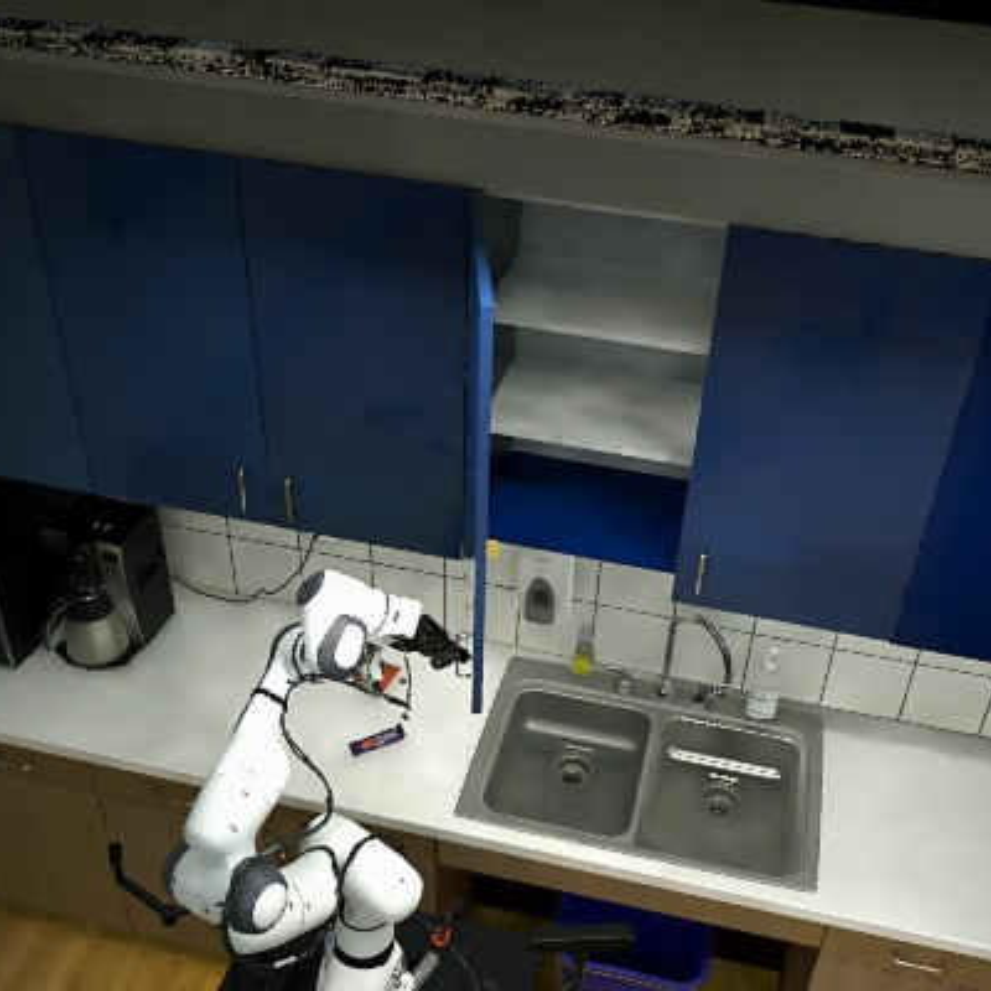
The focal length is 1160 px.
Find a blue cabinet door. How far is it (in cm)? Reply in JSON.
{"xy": [484, 345], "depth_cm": 170.3}
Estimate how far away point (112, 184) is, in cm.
217.5
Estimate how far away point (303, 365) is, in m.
2.310
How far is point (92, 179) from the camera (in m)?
2.178
